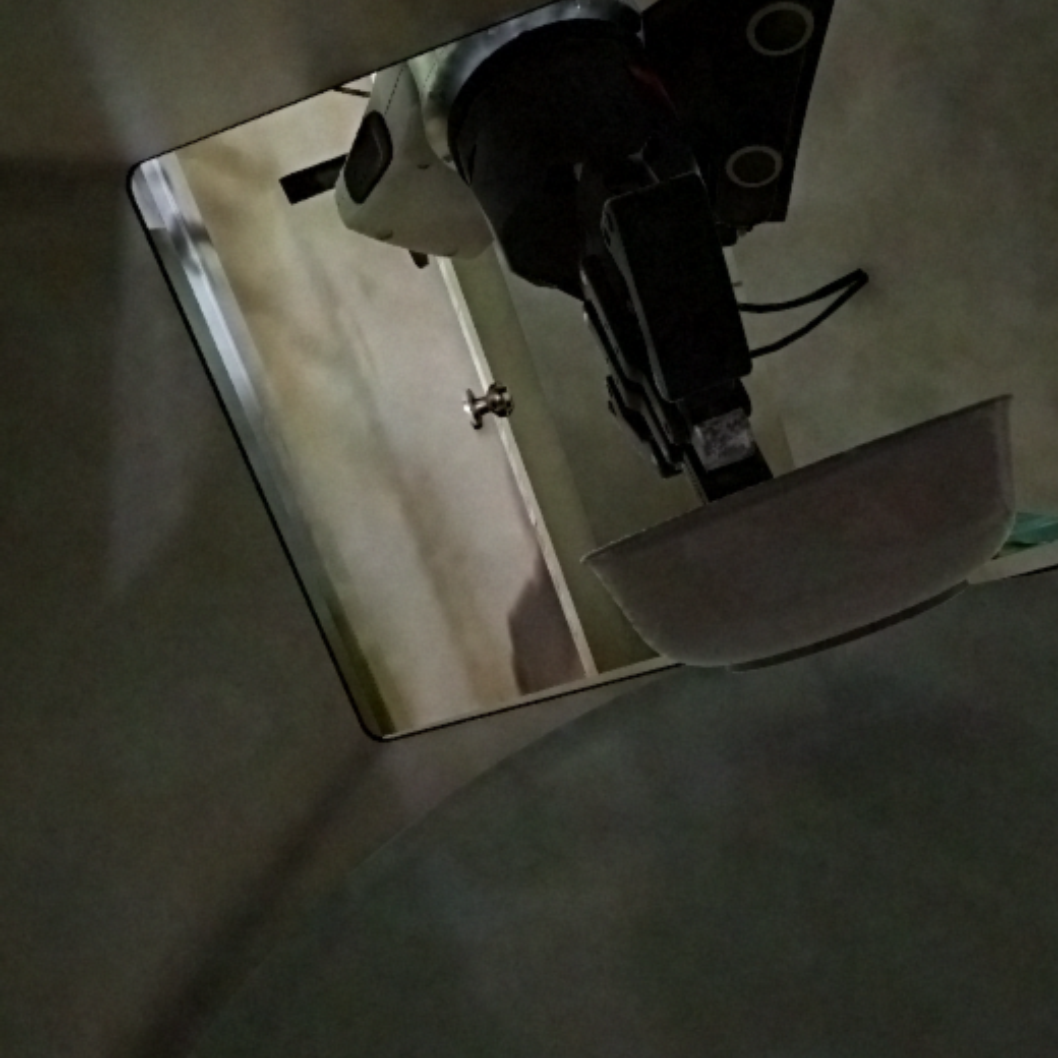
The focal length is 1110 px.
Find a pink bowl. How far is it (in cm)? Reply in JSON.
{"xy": [792, 548], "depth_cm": 23.8}
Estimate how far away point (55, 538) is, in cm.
27.7
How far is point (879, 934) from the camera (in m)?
0.21
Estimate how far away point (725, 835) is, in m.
0.26
